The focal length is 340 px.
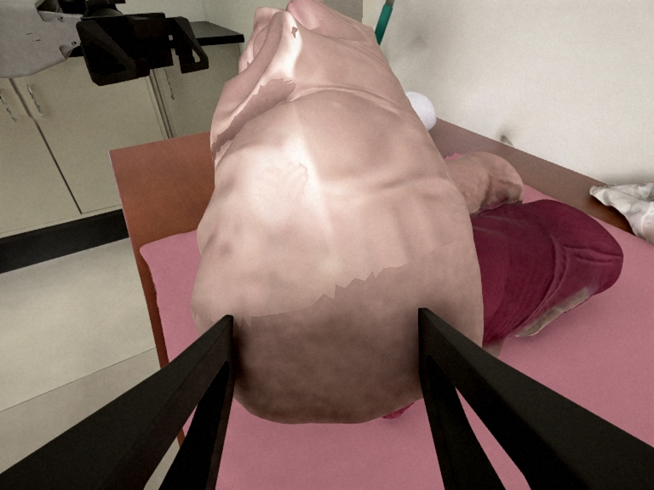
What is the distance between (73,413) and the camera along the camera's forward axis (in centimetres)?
111.5

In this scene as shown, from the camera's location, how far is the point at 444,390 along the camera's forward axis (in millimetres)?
98

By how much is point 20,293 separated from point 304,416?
196.6 cm

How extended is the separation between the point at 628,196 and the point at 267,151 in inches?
25.86

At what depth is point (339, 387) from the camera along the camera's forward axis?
107mm

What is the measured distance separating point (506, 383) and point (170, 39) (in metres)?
1.730

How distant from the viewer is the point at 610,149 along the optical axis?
63.0cm

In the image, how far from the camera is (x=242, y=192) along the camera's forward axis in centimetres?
12.6

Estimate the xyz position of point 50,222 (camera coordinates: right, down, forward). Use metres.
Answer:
(-1.252, -0.102, 1.560)

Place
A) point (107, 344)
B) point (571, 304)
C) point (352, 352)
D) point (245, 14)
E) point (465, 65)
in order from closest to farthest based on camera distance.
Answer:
1. point (352, 352)
2. point (571, 304)
3. point (465, 65)
4. point (107, 344)
5. point (245, 14)

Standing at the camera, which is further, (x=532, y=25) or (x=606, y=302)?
(x=532, y=25)

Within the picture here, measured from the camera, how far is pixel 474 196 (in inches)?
16.08

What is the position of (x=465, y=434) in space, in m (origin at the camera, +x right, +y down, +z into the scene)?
(0.037, 0.050, 0.091)

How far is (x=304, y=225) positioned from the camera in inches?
4.76

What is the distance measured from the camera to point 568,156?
69.5 cm

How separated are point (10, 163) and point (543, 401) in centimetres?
188.1

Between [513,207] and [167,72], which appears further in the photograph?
[167,72]

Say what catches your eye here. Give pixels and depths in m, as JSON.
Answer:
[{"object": "rolled beige towel", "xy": [324, 203], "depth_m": 0.125}]
